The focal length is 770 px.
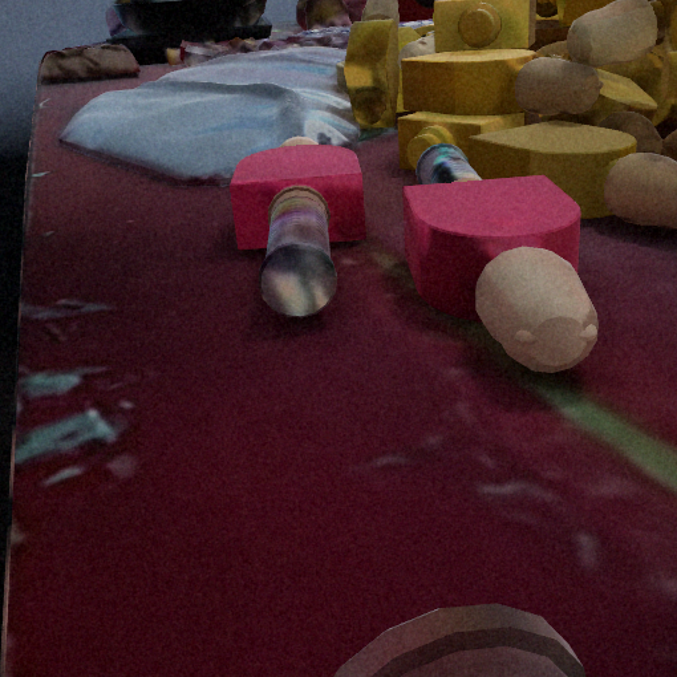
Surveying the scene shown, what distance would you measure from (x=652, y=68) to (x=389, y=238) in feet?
0.69

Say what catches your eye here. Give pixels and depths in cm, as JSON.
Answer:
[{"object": "pink toy", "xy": [528, 284], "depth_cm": 18.2}]

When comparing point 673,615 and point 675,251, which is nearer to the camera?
point 673,615

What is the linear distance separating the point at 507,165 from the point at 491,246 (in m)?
0.12

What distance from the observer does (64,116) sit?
65.7cm

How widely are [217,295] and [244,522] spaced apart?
12.0cm

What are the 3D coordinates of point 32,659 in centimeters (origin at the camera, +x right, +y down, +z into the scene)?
(-4.8, 5.0, 12.3)

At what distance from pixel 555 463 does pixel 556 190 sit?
0.12 m

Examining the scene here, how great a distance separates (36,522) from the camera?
15.4cm

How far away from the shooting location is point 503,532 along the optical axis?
0.14 metres

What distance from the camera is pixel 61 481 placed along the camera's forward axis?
166mm

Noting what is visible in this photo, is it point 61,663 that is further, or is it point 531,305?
point 531,305

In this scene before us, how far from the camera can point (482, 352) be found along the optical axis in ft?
0.67

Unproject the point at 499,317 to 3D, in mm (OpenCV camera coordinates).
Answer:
(39, -5, 184)

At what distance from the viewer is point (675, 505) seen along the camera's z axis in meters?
0.14

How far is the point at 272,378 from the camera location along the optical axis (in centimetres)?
20.0

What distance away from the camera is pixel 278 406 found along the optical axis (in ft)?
0.61

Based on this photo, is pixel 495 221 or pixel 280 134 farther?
pixel 280 134
